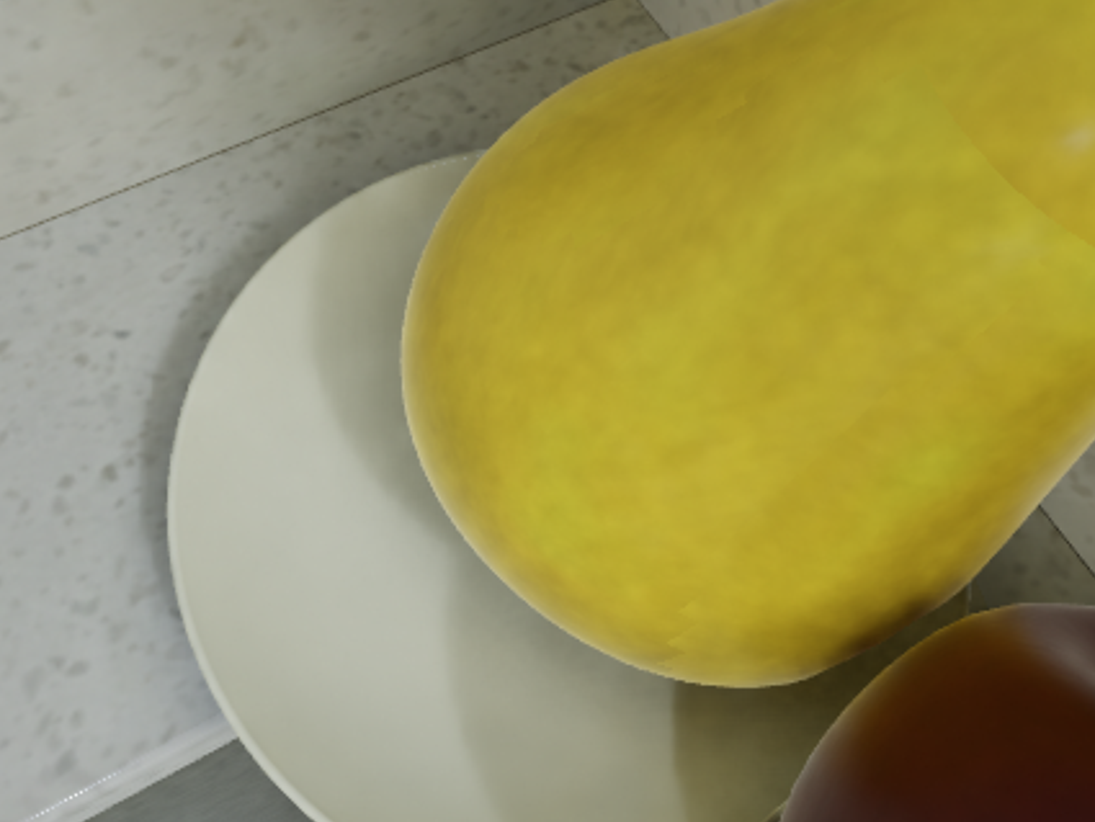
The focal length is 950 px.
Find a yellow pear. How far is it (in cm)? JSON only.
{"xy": [877, 155], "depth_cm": 6.6}
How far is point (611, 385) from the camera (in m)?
0.081
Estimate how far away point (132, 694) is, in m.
0.126
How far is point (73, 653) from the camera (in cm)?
12.8
